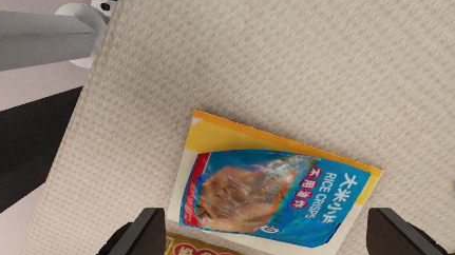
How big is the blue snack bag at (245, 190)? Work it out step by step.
Physical size: about 18.4 cm
Opposite edges: (186, 181), (351, 208)
Apparent size = sqrt((351 - 186)^2 + (208 - 181)^2) = 167 px
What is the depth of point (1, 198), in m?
0.425
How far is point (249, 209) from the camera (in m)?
0.223
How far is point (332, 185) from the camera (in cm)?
22.4
